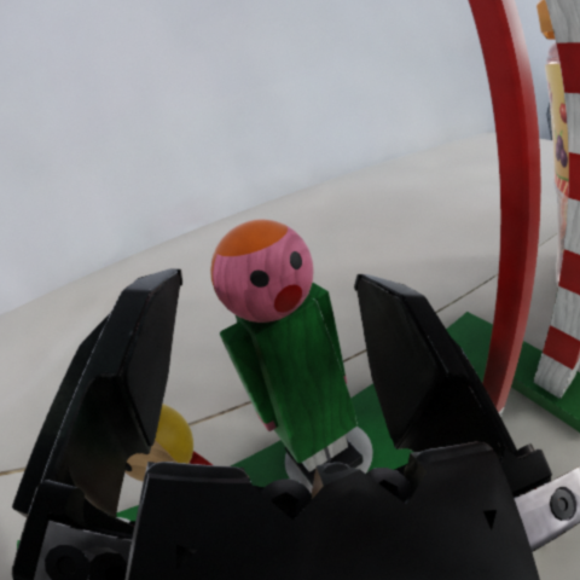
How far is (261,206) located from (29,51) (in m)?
0.50

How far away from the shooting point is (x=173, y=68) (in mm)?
437

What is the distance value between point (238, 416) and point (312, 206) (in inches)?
14.78

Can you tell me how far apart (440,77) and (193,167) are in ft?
1.91

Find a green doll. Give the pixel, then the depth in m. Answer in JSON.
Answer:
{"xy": [306, 367], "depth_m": 0.109}

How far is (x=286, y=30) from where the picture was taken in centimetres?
47.0

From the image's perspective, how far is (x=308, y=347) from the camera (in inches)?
4.22

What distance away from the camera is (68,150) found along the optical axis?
0.43 m

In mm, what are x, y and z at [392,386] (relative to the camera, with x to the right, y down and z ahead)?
(26, 24, 80)

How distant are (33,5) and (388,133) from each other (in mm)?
714

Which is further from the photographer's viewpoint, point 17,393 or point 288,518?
point 17,393

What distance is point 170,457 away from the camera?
0.10 metres

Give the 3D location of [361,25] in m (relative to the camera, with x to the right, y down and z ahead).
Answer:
(0.156, -0.506, 0.506)

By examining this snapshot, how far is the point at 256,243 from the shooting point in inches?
3.42

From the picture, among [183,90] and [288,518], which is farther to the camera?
[183,90]

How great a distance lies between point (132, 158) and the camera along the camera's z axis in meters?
0.48

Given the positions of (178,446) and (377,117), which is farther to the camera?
(377,117)

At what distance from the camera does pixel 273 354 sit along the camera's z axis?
101mm

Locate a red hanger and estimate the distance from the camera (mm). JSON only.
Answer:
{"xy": [505, 24], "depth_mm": 37}
